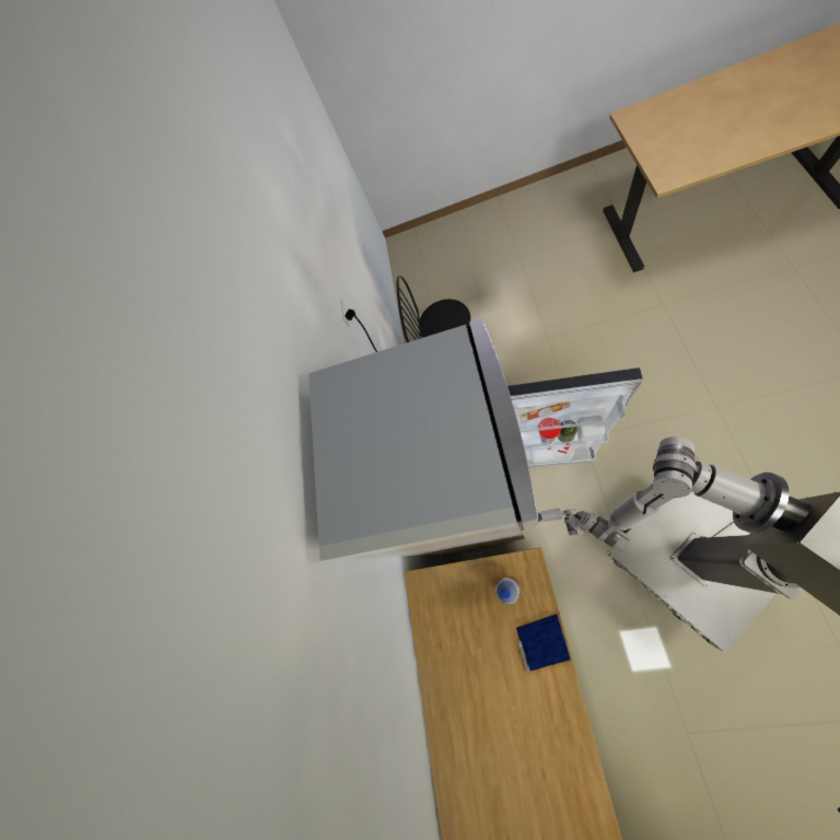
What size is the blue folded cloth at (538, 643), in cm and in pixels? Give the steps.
True size: about 17.4 cm
Edge pixels: (520, 649), (564, 636)
Size in pixels = sqrt((564 - 520)^2 + (649 - 636)^2) = 46 px
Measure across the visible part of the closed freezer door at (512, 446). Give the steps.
True size: about 58.2 cm
Edge pixels: (479, 319), (535, 529)
Size in pixels = sqrt((535 - 479)^2 + (529 - 319)^2) = 217 px
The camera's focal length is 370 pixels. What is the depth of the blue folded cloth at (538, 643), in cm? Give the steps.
Depth = focal length * true size / size in pixels = 370 * 17.4 / 46 = 140.0 cm
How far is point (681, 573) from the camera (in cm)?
172.3
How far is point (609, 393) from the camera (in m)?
1.42
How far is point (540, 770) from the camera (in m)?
1.30
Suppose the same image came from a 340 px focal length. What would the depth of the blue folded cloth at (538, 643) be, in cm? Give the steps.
Depth = focal length * true size / size in pixels = 340 * 17.4 / 46 = 128.6 cm
